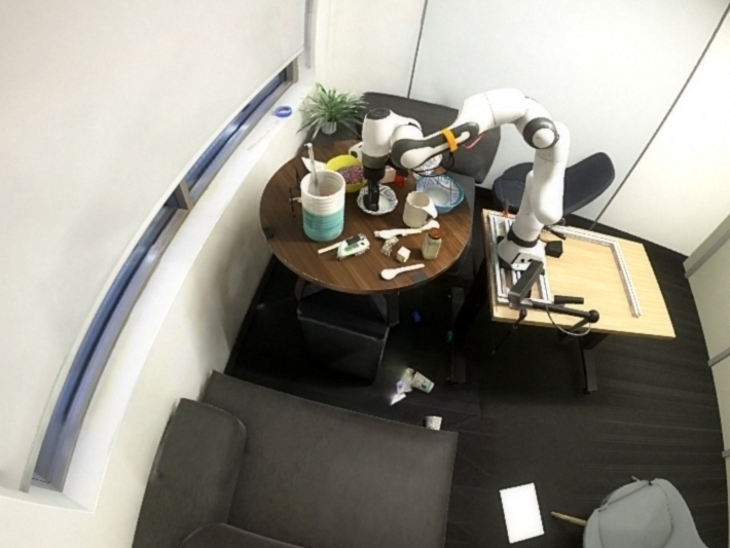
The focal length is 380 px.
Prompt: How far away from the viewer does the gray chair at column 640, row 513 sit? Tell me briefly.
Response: Somewhere near 4.1 ft.

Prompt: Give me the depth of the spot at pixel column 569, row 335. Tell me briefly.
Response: Estimated at 4.6 ft.

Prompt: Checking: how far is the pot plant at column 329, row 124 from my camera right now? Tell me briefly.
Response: 7.5 ft.

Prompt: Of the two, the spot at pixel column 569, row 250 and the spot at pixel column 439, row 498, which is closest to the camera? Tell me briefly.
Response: The spot at pixel column 439, row 498 sits closer.

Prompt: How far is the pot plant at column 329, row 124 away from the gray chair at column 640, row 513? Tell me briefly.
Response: approx 9.4 ft

